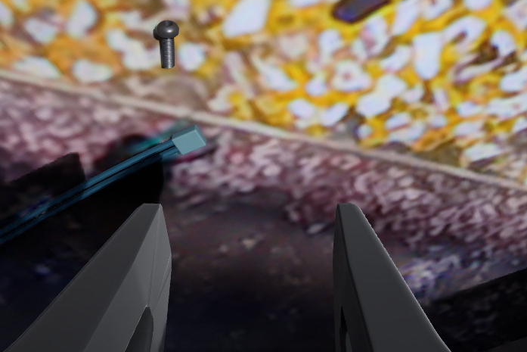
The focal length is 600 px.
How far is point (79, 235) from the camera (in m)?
0.24
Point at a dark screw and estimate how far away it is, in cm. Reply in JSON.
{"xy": [165, 27], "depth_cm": 18.6}
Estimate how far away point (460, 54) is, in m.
0.21
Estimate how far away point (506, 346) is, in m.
0.24
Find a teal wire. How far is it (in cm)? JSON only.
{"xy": [187, 144], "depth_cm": 21.5}
